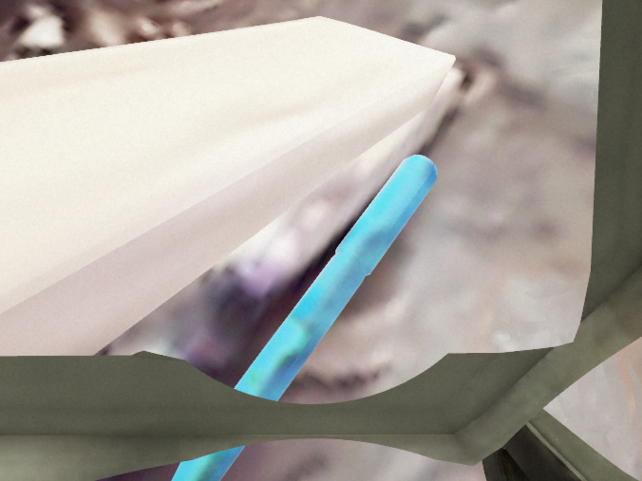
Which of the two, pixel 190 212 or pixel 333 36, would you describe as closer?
pixel 190 212

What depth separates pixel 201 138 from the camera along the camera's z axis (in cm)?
7.8

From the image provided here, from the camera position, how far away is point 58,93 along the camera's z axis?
88mm

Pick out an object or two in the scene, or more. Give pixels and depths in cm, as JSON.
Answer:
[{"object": "blue marker pen", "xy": [307, 327], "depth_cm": 11.6}]

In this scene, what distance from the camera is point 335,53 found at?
0.149 meters

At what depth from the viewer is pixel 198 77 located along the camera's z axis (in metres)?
0.108

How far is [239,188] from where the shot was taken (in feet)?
0.231

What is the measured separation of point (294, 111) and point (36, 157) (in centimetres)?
5.0

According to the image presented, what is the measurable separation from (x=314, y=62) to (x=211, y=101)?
0.172 feet

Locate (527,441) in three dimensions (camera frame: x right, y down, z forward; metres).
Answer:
(0.038, 0.038, 0.082)

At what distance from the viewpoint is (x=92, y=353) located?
0.054m

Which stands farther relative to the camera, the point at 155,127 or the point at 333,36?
the point at 333,36

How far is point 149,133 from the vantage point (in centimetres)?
7.7

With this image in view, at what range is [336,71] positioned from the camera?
0.129 metres

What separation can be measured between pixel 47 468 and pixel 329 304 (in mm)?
105

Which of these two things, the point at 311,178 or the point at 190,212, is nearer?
the point at 190,212

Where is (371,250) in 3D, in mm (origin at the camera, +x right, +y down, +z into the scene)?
(14, 3, 126)

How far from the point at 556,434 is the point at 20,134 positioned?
0.106 metres
